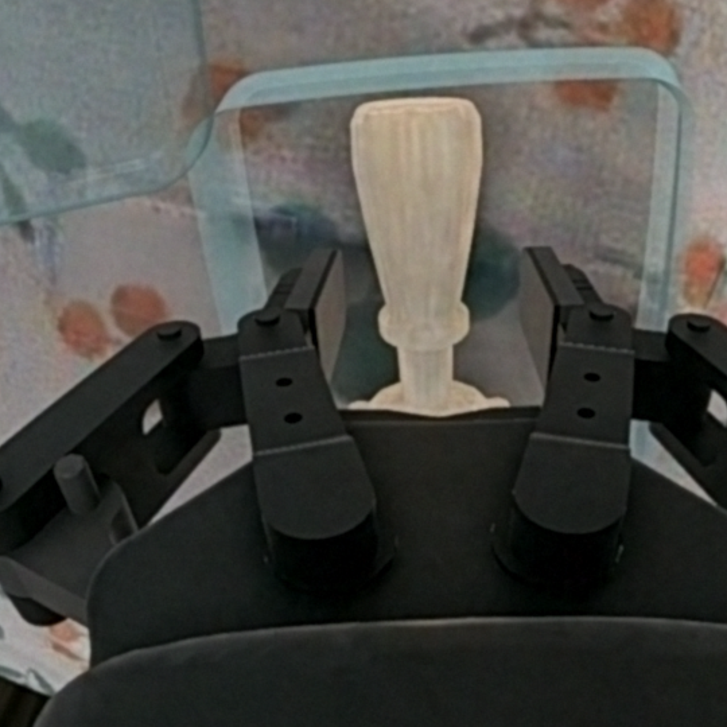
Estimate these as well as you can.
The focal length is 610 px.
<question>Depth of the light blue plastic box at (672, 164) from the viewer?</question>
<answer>Close to 14.5 centimeters.</answer>
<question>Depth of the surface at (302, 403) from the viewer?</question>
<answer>Close to 8.2 centimeters.</answer>
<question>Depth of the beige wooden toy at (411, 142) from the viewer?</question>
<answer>Close to 12.1 centimeters.</answer>
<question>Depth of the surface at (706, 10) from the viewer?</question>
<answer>Close to 12.5 centimeters.</answer>
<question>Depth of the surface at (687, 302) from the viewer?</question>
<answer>Close to 16.9 centimeters.</answer>
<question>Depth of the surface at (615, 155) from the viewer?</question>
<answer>Close to 14.8 centimeters.</answer>
